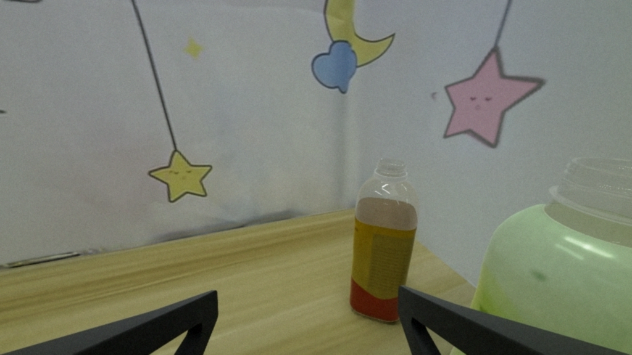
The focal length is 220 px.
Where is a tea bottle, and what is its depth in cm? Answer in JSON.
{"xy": [376, 277], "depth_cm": 21.0}
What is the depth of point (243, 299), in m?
0.259
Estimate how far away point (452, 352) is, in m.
0.161
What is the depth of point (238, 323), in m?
0.231
